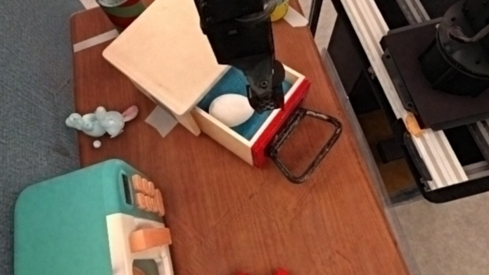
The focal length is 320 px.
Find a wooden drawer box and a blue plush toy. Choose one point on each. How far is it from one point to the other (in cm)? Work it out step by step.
Wooden drawer box: pixel (159, 62), depth ≈ 39.8 cm
Blue plush toy: pixel (100, 116), depth ≈ 44.7 cm
Offset across the image ≈ 11.4 cm
Depth offset = 44.7 − 39.8 = 4.9 cm
Straight-line distance = √(offset across the image² + depth offset²) = √(11.4² + 4.9²) = 12.4 cm
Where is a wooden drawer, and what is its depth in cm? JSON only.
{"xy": [233, 141], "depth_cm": 39.4}
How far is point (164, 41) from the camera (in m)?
0.41
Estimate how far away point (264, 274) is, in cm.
39.5
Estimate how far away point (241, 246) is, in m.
0.41
